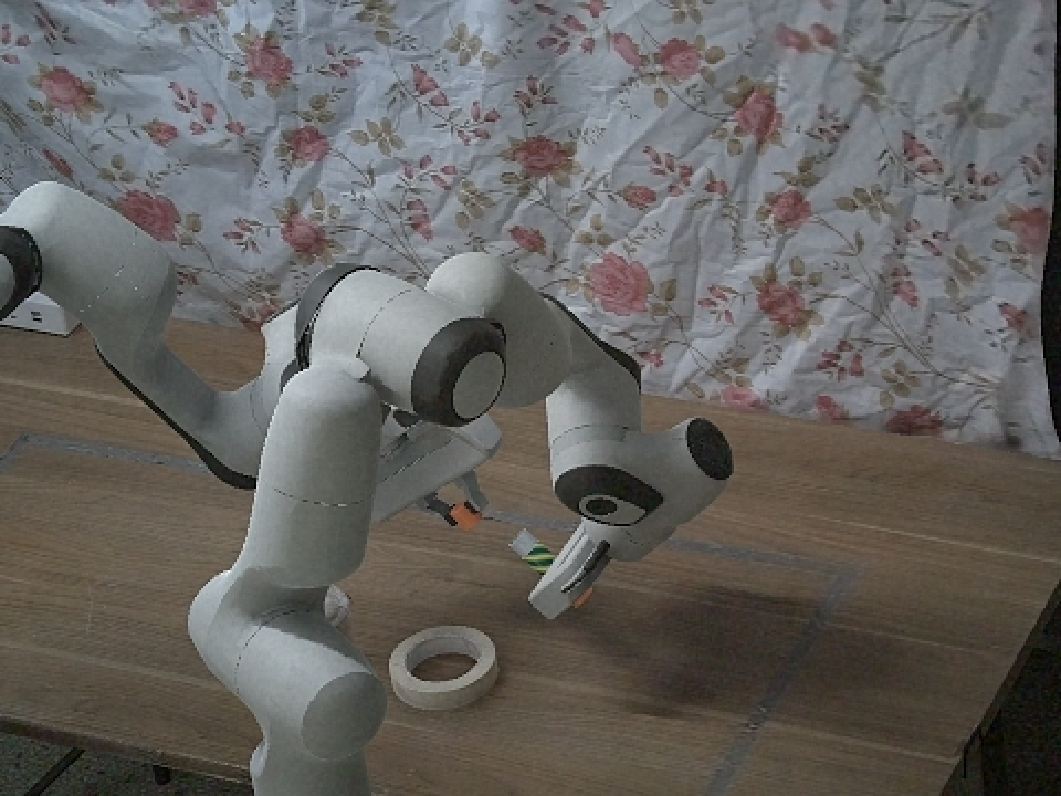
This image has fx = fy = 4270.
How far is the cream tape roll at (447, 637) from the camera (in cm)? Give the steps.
Real span ≈ 11.6 cm
Edge pixels: (389, 667), (497, 667)
Span in the image = 497 − 389 = 108 px
Depth = focal length × real span ÷ span in the image = 4270 × 11.6 ÷ 108 = 458.6 cm
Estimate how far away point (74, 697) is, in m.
4.583
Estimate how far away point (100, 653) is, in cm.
464.2
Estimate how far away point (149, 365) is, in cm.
434.8
